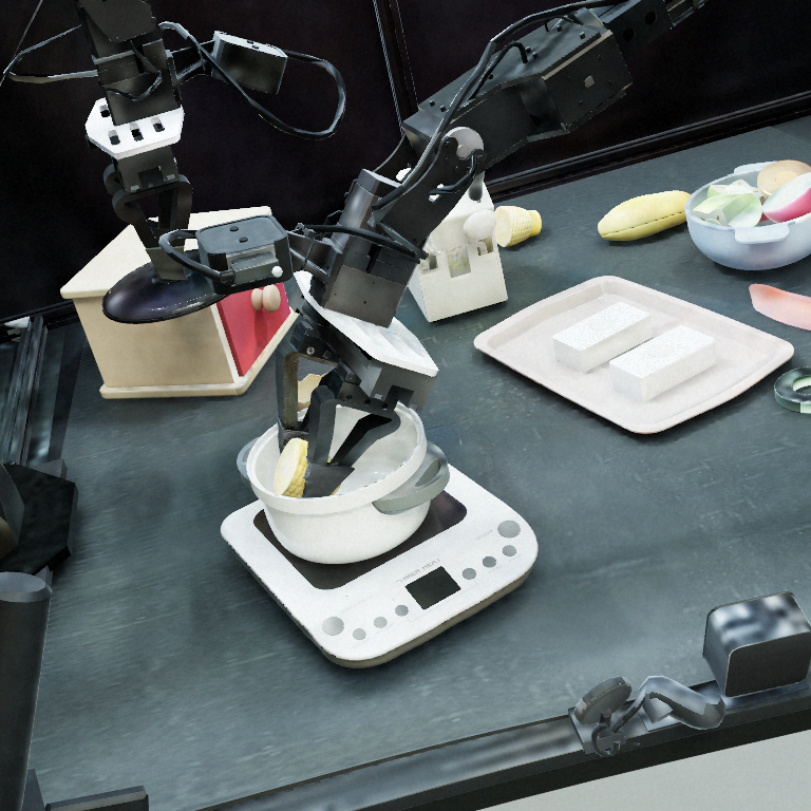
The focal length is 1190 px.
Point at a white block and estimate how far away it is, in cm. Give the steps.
Location: (667, 358)
Opposite edges: (615, 387), (711, 336)
Span in the image = √((711 − 615)² + (387 − 336)²) = 109 px
True span ≈ 7.8 cm
Depth = focal length × true span ÷ span in the image = 1190 × 7.8 ÷ 109 = 85.2 cm
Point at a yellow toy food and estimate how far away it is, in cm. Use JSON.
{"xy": [520, 222], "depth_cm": 113.4}
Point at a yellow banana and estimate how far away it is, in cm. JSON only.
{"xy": [646, 210], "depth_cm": 107.5}
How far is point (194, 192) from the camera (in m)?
1.243
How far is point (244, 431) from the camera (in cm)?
97.9
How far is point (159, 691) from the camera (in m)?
0.732
